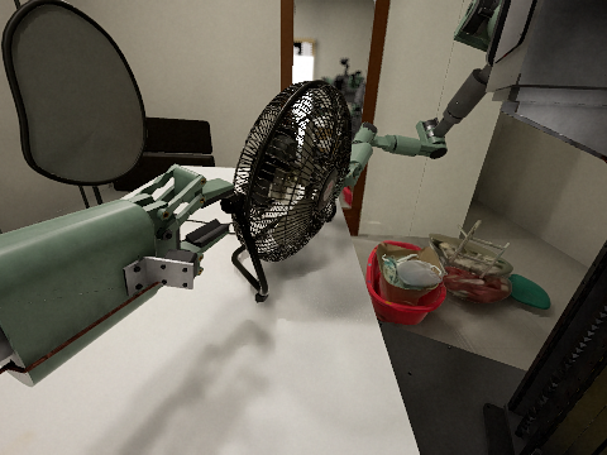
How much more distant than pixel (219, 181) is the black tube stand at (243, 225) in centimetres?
4.6 cm
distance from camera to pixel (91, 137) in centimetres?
131.6 cm
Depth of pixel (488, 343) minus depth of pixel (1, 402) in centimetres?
106.1 cm
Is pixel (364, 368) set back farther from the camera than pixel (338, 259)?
nope
